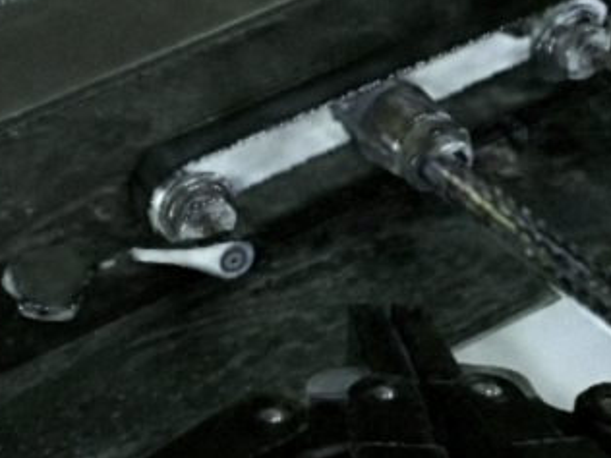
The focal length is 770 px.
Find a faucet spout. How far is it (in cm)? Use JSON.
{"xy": [474, 192], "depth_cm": 30.7}
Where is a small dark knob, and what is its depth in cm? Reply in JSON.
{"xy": [37, 283], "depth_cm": 25.8}
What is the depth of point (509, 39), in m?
0.363
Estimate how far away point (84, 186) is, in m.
0.345
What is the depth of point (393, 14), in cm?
35.5
